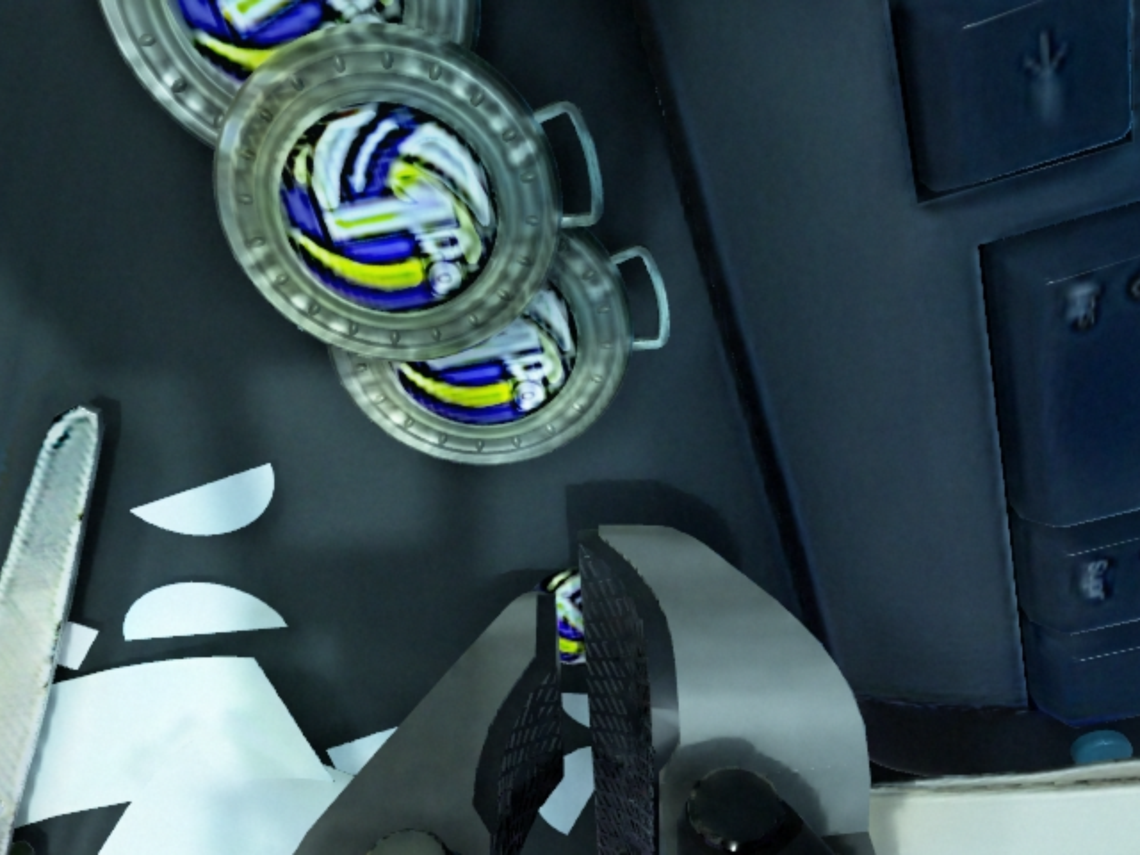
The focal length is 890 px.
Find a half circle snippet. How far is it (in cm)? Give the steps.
Pixel: (148, 620)
Edges: (126, 613), (265, 602)
Size in the image = √((265 - 126)² + (613 - 602)²) = 139 px
True size ≈ 1.9 cm
Distance = focal length · true size / size in the image = 890 · 1.9 / 139 = 12.2 cm
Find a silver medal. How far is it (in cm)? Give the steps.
Pixel: (447, 227)
Edges: (226, 110), (549, 272)
Size in the image = √((549 - 226)² + (272 - 110)²) = 361 px
True size ≈ 3.6 cm
Distance = focal length · true size / size in the image = 890 · 3.6 / 361 = 8.9 cm
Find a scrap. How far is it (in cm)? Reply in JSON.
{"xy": [237, 499], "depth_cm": 11.6}
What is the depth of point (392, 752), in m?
0.096
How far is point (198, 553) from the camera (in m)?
0.123
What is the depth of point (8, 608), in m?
0.117
